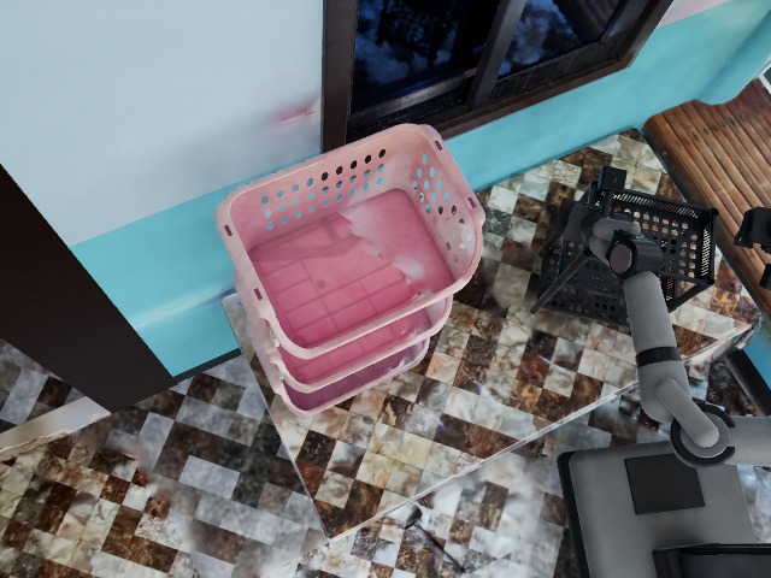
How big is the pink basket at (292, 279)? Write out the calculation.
Real size ≈ 35.3 cm
Edges: (244, 287), (468, 184)
Size in the image = √((468 − 244)² + (287 − 184)²) = 247 px
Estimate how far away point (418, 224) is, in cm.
123.8
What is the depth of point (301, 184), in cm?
110.3
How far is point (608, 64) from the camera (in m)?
1.535
